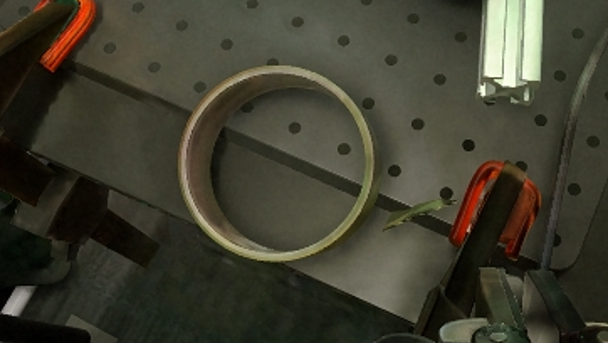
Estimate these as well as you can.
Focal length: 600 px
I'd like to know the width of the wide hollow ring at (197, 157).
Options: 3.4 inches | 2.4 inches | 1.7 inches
3.4 inches

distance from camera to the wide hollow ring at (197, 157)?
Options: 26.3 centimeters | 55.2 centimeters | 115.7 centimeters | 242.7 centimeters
26.3 centimeters

